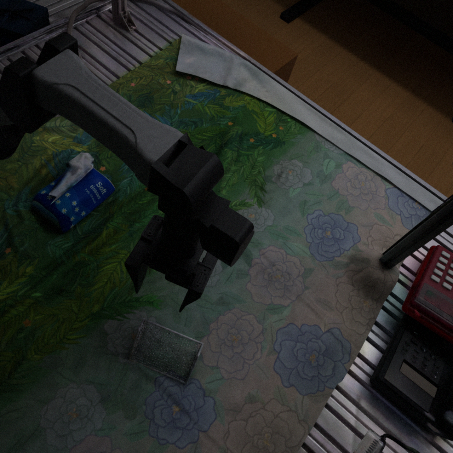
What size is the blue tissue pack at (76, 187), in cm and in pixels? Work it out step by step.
Real size: about 14.1 cm
Edge pixels: (43, 218), (97, 170)
Size in pixels = sqrt((97 - 43)^2 + (218 - 170)^2) = 72 px
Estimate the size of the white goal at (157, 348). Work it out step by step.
Real size: about 11.1 cm
Edge pixels: (134, 338), (195, 364)
Size in pixels = sqrt((195 - 134)^2 + (364 - 338)^2) = 66 px
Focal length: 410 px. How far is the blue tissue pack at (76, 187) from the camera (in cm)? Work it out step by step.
Distance from the camera = focal length * real size / size in pixels = 410 * 14.1 / 72 = 80.3 cm
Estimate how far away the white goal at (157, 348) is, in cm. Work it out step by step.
Distance from the camera = focal length * real size / size in pixels = 410 * 11.1 / 66 = 69.0 cm
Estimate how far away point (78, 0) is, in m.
1.297
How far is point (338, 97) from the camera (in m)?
2.272
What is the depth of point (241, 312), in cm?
79.0
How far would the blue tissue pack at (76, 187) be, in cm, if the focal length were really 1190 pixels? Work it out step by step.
Distance from the camera = focal length * real size / size in pixels = 1190 * 14.1 / 72 = 233.0 cm
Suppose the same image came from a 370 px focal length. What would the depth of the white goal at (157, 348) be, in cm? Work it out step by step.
Distance from the camera = focal length * real size / size in pixels = 370 * 11.1 / 66 = 62.2 cm
